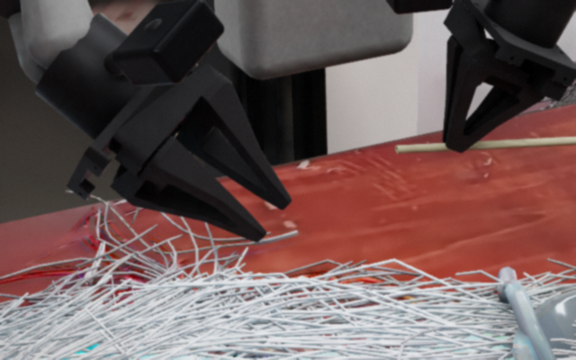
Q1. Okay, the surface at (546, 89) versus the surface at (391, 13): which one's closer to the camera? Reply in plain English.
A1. Between the surface at (546, 89) and the surface at (391, 13), the one closer to the camera is the surface at (546, 89).

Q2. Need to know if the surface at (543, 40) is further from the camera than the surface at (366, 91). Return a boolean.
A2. False

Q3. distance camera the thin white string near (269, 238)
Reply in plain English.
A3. The camera depth at the thin white string near (269, 238) is 112.6 cm.

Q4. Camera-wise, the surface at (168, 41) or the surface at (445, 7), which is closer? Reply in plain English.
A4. Measured from the camera, the closer of the surface at (168, 41) and the surface at (445, 7) is the surface at (168, 41).

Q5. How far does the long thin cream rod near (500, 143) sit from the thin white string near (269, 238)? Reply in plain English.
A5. A string stretched from the thin white string near (269, 238) to the long thin cream rod near (500, 143) would measure 18.5 cm.

